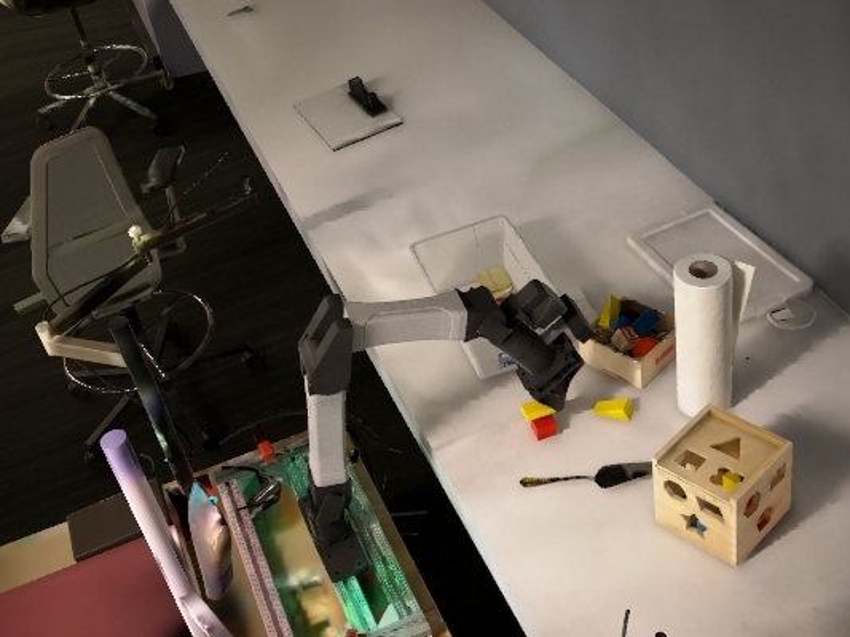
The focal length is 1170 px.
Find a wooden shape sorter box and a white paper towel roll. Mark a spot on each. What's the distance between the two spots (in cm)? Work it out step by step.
Wooden shape sorter box: at (766, 473), depth ≈ 163.9 cm
White paper towel roll: at (697, 316), depth ≈ 178.6 cm
Difference in the image plane ≈ 22.5 cm
Depth difference = 178.6 - 163.9 = 14.7 cm
Total distance = sqrt(difference in the image plane^2 + depth difference^2) = sqrt(22.5^2 + 14.7^2) = 26.9 cm
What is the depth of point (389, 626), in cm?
184.4
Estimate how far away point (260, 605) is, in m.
1.923
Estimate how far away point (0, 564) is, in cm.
215.4
